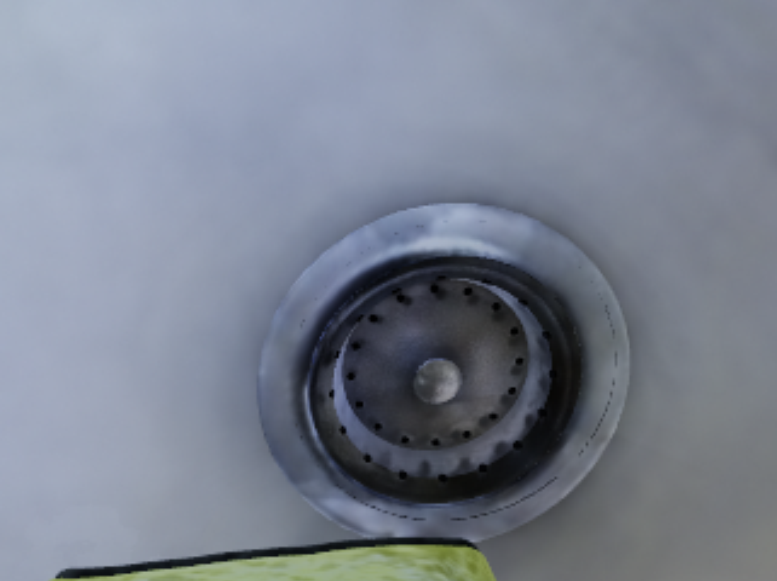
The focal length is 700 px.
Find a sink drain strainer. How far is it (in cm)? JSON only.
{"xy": [482, 349], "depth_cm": 22.7}
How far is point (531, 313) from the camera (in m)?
0.21
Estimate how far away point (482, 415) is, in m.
0.24
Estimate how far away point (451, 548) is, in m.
0.11
